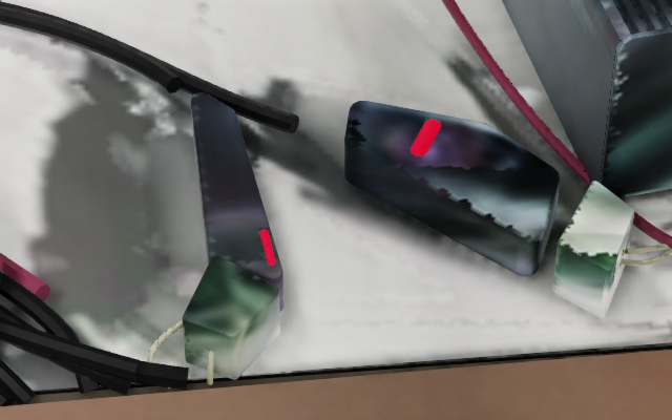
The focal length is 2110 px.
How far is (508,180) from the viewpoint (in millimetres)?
587

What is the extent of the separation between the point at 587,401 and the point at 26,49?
217 mm

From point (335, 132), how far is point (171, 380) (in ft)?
0.35

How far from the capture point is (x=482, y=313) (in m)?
0.58

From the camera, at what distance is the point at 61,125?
0.63 meters

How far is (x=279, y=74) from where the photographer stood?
2.108ft

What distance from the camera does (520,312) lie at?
57.6cm

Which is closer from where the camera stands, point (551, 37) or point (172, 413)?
point (172, 413)

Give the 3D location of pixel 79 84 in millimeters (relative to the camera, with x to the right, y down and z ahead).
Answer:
(-78, -38, 639)

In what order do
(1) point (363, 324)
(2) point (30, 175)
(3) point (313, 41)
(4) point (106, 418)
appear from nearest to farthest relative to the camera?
(4) point (106, 418) → (1) point (363, 324) → (2) point (30, 175) → (3) point (313, 41)

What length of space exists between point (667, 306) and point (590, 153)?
0.05 meters

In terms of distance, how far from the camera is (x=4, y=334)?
1.830ft

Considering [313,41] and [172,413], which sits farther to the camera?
[313,41]

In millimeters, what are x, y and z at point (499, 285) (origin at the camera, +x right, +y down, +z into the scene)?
(45, 21, 583)

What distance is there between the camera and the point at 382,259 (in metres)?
0.59

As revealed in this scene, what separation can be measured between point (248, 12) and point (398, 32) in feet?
0.16

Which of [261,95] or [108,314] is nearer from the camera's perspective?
[108,314]

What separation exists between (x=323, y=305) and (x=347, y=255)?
19mm

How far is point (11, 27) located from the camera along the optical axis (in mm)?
657

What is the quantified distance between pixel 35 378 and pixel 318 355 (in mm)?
76

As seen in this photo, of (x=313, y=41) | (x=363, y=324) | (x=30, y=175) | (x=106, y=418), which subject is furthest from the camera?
(x=313, y=41)

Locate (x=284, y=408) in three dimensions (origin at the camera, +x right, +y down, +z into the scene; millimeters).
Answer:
(-13, 51, 540)

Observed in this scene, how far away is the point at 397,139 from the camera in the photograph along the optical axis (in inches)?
23.53
